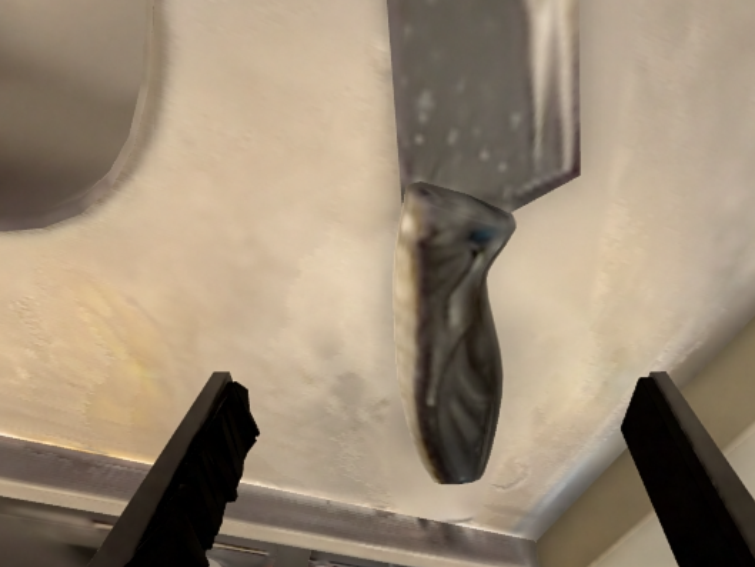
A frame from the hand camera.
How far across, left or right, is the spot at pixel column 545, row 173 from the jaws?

About 3.0 cm to the right.

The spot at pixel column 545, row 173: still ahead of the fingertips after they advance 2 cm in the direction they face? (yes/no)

Yes

